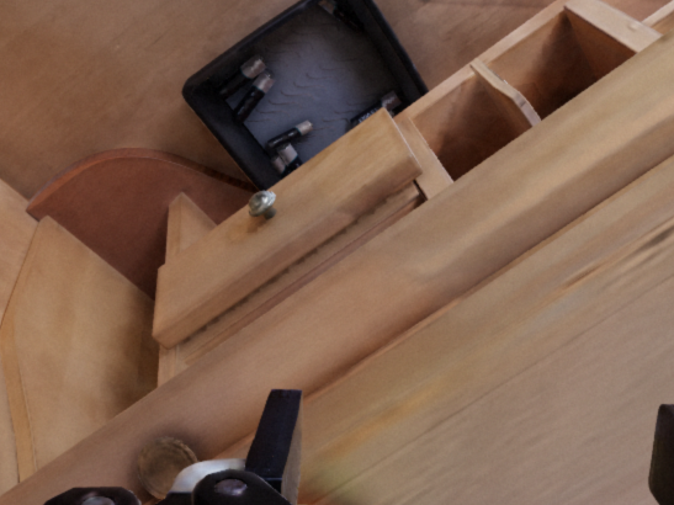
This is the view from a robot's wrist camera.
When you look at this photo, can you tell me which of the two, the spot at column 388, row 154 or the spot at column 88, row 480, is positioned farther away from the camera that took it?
The spot at column 388, row 154
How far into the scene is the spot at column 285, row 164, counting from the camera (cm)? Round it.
About 67 cm
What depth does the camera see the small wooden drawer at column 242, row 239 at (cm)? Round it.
About 49 cm
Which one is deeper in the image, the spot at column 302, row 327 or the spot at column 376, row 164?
The spot at column 376, row 164
